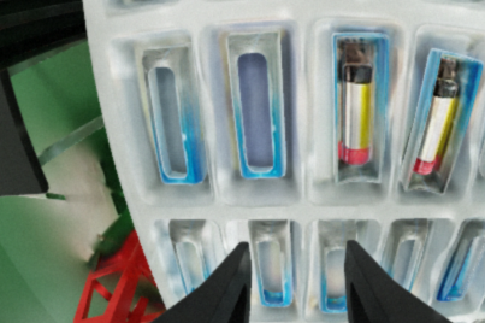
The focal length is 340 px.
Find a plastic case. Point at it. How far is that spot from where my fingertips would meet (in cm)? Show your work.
Where the fingertips would meet: at (298, 253), depth ≈ 11.8 cm
Plastic case: at (250, 40), depth ≈ 14.7 cm
Ahead = object depth − fingertip depth = 14.7 − 11.8 = 2.9 cm
Right of the fingertips ≈ -2.0 cm
Down from the fingertips ≈ -9.1 cm
Total distance = √(ahead² + right² + down²) = √(2.9² + (-2.0)² + (-9.1)²) = 9.8 cm
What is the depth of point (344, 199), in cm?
19.3
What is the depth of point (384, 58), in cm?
14.8
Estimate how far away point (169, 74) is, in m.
0.173
